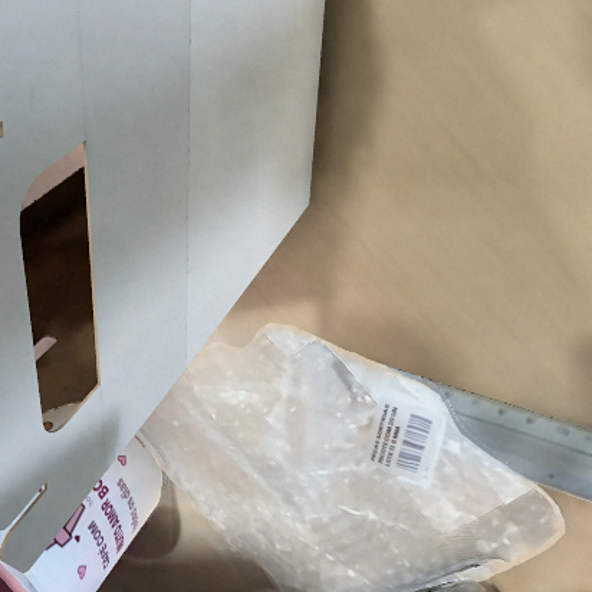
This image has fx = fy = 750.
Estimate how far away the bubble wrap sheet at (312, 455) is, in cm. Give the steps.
True size ~ 14.7 cm
Opposite edges: (202, 353), (449, 581)
Size in the image = sqrt((449 - 202)**2 + (581 - 353)**2) = 336 px
Distance = focal length * true size / size in the image = 750 * 14.7 / 336 = 32.8 cm
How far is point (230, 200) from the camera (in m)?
0.202
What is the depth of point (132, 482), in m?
0.361
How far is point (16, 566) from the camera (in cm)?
15.0
